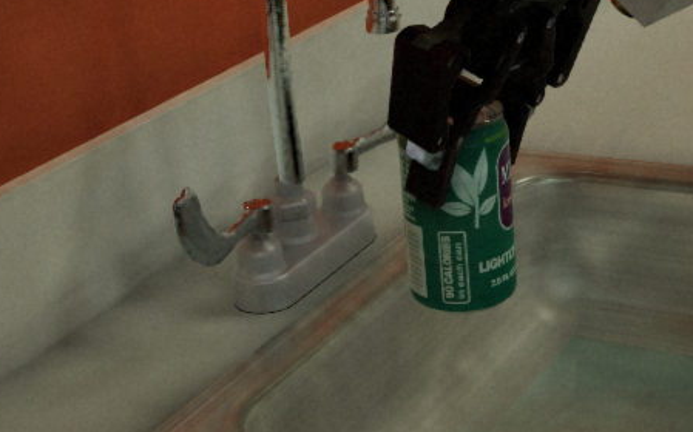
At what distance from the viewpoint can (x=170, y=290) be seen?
3.020ft

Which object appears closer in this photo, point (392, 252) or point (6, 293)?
point (6, 293)

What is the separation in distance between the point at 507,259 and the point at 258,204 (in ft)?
0.626

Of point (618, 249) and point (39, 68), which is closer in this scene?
point (39, 68)

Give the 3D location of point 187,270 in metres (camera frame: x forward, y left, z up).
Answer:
(0.948, 0.106, -0.037)

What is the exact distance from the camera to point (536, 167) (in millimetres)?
1058

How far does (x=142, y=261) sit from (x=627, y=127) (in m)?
0.418

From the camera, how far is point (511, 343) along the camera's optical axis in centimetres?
102.2

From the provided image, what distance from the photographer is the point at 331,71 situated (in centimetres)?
110.3

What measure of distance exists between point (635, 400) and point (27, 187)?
0.424 m

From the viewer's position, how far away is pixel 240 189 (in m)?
1.015

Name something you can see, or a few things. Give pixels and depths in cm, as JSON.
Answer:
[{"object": "faucet handle", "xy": [209, 250], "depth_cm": 80.3}]

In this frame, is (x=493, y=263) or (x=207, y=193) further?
(x=207, y=193)

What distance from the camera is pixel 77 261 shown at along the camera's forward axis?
34.37 inches

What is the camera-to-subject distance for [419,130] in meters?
0.656

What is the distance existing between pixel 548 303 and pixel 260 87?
269 mm

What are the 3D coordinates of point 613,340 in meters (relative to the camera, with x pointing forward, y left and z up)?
(1.033, -0.193, -0.090)

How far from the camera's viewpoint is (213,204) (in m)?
0.989
